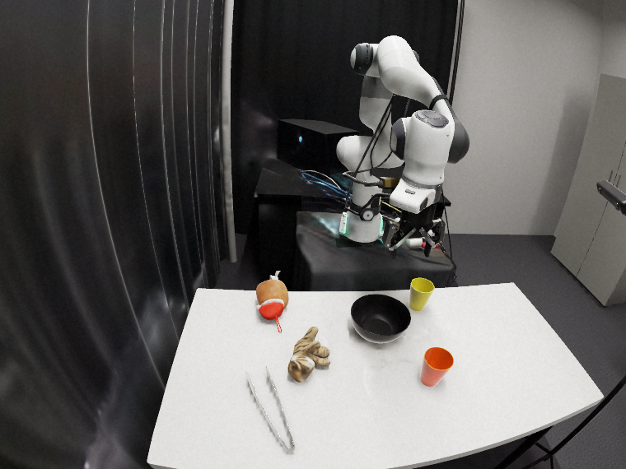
<question>Distance of the surface at (249, 256) from the lens (inches)?</question>
<answer>99.6 inches or so.</answer>
<question>Find the depth of the yellow cup at (418, 298). In inches, please.</question>
<answer>37.6 inches.</answer>
<question>How far back from the lens is the orange cup at (436, 360) (inches)?</question>
<answer>I'd estimate 29.8 inches.</answer>
<question>depth from camera for the surface at (421, 109)
In inches, please.</question>
<answer>Looks like 92.2 inches.</answer>
<question>How far off is the surface at (203, 20) from whoever took this picture (inches)?</question>
<answer>Around 54.1 inches.</answer>
<question>Distance from camera: which is greater, the surface at (327, 383) or the black bowl at (385, 315)?</question>
<answer>The black bowl at (385, 315).</answer>
<question>At what distance from the camera does the surface at (339, 237) appear (inches)?</question>
<answer>Approximately 50.5 inches.</answer>
<question>Between the black bowl at (385, 315) and the yellow cup at (418, 298), how far is it (inches)?</question>
<answer>Straight line: 4.5 inches.</answer>
